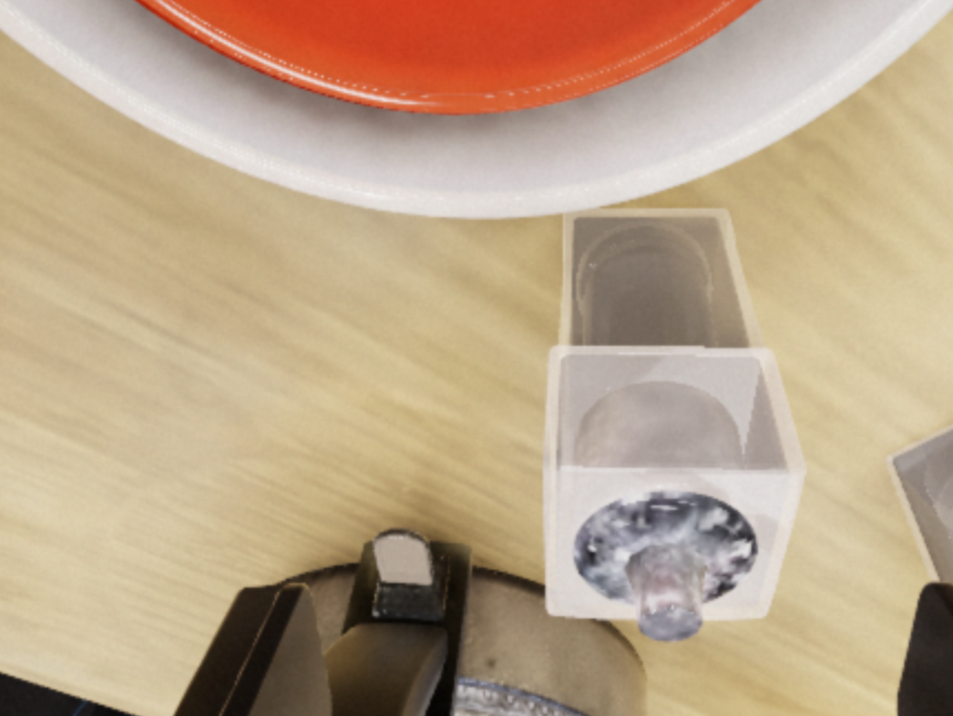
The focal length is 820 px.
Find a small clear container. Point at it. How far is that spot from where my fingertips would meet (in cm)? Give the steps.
Where the fingertips would meet: pixel (613, 606), depth ≈ 10.0 cm
Small clear container: pixel (710, 486), depth ≈ 11.6 cm
Ahead = object depth - fingertip depth = 11.6 - 10.0 = 1.6 cm
Right of the fingertips ≈ 1.5 cm
Down from the fingertips ≈ -1.2 cm
Total distance = √(ahead² + right² + down²) = √(1.6² + 1.5² + (-1.2)²) = 2.5 cm
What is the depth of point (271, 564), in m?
0.26
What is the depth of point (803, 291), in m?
0.19
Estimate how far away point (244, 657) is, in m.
0.08
